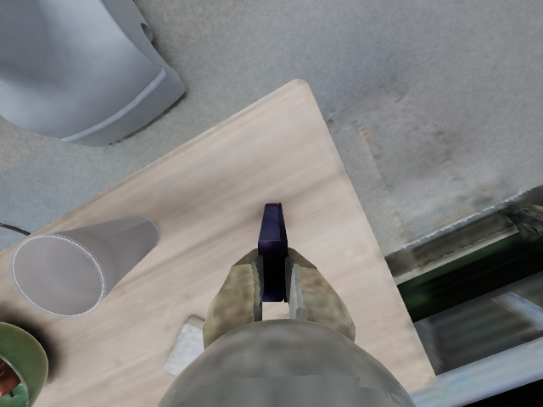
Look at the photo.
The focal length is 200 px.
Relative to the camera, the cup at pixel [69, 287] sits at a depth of 232 mm.
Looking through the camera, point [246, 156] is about 289 mm away.
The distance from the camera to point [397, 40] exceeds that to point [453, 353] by 217 mm.
